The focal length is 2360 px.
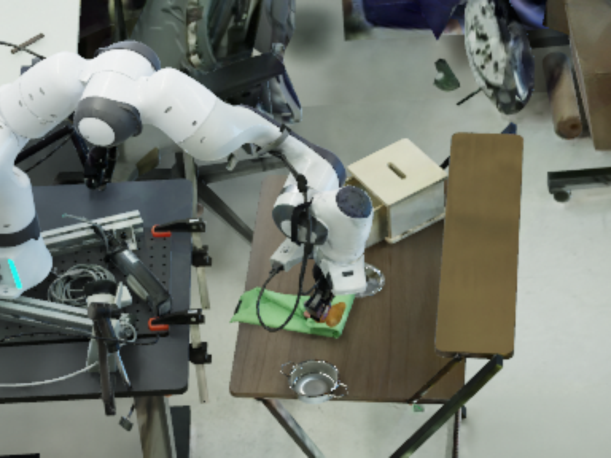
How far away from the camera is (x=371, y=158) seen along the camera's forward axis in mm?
4817

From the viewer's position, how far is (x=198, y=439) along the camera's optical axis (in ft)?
17.654

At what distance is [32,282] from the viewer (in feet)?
15.075

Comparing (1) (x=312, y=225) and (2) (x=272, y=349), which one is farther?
(2) (x=272, y=349)

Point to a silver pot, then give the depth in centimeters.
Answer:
(317, 372), 452.8 centimeters

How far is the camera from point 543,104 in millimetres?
6219

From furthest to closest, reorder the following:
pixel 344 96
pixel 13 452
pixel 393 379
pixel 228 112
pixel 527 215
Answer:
pixel 344 96, pixel 527 215, pixel 13 452, pixel 393 379, pixel 228 112

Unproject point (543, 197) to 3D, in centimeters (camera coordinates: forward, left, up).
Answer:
(594.2, -59.9, 7.8)

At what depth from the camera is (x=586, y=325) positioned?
5.597 metres

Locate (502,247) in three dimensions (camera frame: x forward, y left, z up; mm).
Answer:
(4577, -381, -35)

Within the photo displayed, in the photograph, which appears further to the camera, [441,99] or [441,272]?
[441,99]

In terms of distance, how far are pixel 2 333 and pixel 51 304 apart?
0.112m

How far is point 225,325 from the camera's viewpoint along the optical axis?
565.5cm

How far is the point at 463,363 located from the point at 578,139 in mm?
1700

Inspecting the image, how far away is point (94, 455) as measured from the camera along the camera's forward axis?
535.9cm

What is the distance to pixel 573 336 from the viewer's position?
5.572m

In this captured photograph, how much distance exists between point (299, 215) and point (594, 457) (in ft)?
4.445

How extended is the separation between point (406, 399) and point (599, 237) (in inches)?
58.35
